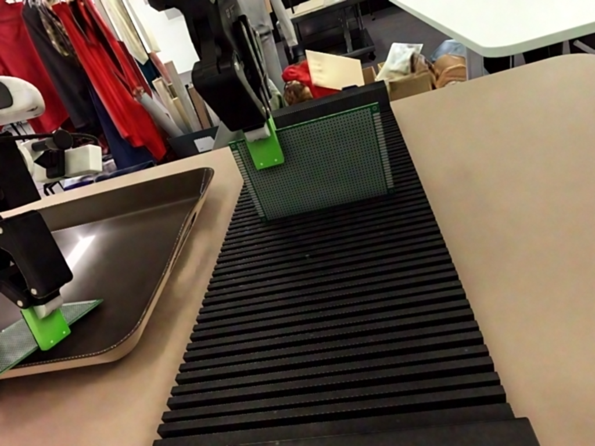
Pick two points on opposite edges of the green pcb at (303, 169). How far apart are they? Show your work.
True size ≈ 12.0 cm
Opposite edges: (245, 186), (386, 147)
Size in the image = √((386 − 245)² + (186 − 147)²) = 146 px
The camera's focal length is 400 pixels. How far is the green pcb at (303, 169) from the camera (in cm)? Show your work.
Distance = focal length × true size / size in the image = 400 × 12.0 / 146 = 32.9 cm
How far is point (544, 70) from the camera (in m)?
0.515
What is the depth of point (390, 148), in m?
0.409
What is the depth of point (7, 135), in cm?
32.1
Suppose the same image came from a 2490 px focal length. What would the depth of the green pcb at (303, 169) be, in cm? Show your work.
Distance = focal length × true size / size in the image = 2490 × 12.0 / 146 = 204.7 cm
